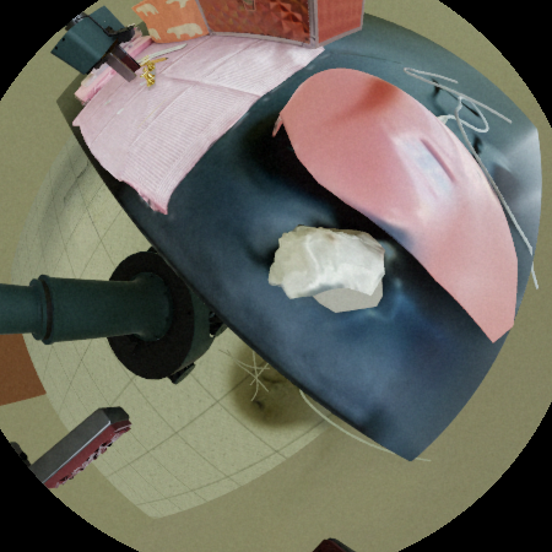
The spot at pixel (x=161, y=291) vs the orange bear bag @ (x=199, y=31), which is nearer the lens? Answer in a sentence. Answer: It's the orange bear bag @ (x=199, y=31).
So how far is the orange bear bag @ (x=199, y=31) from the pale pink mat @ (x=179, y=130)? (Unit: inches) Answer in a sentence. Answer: They're about 11.4 inches apart.
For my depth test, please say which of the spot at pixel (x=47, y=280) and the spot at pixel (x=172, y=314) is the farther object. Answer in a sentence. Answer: The more distant is the spot at pixel (x=172, y=314).
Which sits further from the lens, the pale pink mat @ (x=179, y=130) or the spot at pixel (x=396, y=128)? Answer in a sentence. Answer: It's the pale pink mat @ (x=179, y=130).
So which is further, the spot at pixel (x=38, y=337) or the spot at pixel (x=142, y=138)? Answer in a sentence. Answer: The farther one is the spot at pixel (x=38, y=337).
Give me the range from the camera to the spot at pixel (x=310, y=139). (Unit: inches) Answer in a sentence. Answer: It's about 3.6 inches away.
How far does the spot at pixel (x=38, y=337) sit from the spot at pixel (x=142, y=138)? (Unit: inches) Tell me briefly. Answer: Approximately 17.9 inches.
